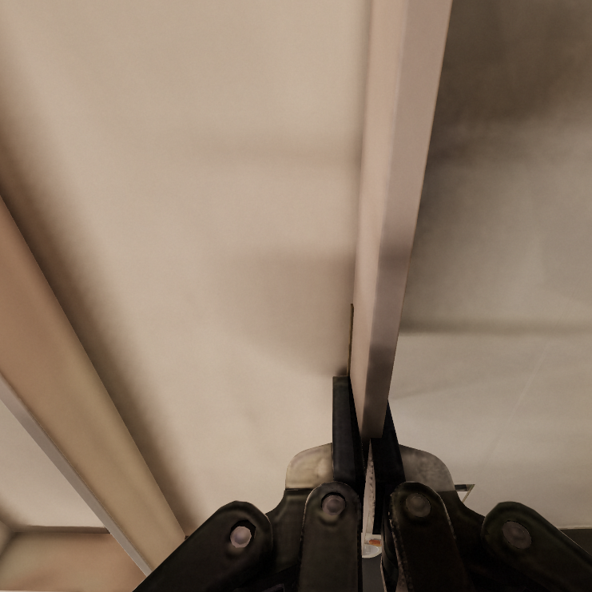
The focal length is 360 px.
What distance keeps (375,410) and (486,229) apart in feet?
0.71

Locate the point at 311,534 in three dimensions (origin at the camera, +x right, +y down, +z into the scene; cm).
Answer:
(0.3, 4.6, 7.0)

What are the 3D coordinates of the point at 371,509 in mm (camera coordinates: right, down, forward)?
(20, 55, 93)

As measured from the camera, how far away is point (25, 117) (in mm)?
79

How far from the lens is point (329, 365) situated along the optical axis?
0.379ft

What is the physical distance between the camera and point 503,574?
6.7 centimetres

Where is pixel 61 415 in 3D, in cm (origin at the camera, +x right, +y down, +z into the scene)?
(-6.5, 3.4, 10.8)

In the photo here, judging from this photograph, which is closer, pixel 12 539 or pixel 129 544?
pixel 129 544

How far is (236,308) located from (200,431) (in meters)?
0.06

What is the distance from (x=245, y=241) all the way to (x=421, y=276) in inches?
8.52

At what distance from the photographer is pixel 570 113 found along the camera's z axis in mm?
201

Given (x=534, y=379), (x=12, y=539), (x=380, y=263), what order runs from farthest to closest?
1. (x=534, y=379)
2. (x=12, y=539)
3. (x=380, y=263)

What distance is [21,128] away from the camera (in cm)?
8.0

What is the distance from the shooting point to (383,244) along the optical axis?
5.9cm

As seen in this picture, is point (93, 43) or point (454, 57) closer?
point (93, 43)

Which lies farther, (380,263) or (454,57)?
(454,57)

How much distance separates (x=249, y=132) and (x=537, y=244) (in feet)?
0.86

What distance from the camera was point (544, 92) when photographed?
195mm

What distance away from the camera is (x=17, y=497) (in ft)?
0.61

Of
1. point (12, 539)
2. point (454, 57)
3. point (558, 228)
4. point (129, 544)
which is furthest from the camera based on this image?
point (558, 228)

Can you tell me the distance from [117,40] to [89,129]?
0.02 meters

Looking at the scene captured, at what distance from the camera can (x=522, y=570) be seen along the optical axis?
6.3cm

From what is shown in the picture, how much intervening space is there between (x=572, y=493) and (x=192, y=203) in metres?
0.68
